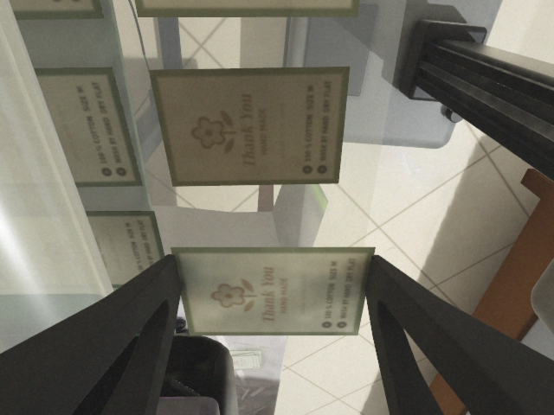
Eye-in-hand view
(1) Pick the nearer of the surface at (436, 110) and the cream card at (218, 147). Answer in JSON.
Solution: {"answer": "cream card at (218, 147)"}
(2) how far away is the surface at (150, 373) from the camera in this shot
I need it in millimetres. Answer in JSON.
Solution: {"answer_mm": 93}
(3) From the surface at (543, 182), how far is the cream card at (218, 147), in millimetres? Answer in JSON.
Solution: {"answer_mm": 1357}
